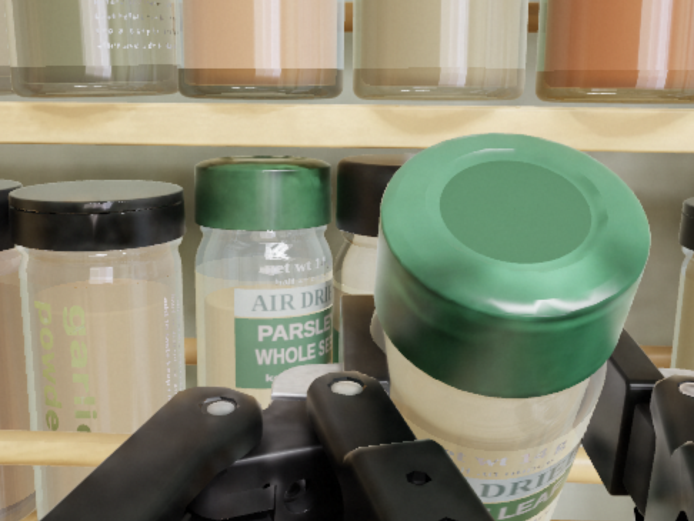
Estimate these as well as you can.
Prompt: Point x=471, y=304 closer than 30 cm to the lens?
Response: Yep.

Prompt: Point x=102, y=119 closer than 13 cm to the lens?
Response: Nope.

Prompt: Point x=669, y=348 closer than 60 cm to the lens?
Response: Yep.

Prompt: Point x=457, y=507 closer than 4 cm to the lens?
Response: Nope.

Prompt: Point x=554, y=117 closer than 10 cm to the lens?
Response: Nope.

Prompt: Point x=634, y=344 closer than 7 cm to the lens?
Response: Nope.

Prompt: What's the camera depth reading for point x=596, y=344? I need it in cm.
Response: Approx. 12.6 cm.

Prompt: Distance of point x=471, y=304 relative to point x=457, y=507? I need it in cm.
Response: Approx. 3.2 cm.

